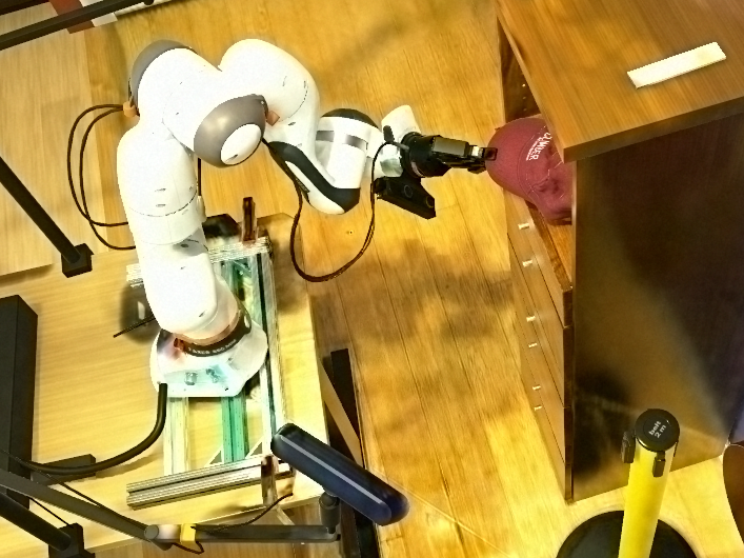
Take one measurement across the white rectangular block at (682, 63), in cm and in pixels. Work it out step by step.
Actual size ≈ 12.3 cm
Edges: (631, 81), (720, 50)
Size in the image = √((720 - 631)² + (81 - 50)²) = 94 px
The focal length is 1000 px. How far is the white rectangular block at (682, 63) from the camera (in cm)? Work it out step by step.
Distance = focal length × actual size / size in the image = 1000 × 12.3 / 94 = 130.9 cm
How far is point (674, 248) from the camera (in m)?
1.518
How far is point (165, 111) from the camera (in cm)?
136.7
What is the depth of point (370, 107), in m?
3.226
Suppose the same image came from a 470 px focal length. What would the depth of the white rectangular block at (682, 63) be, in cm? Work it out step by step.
Distance = focal length × actual size / size in the image = 470 × 12.3 / 94 = 61.5 cm
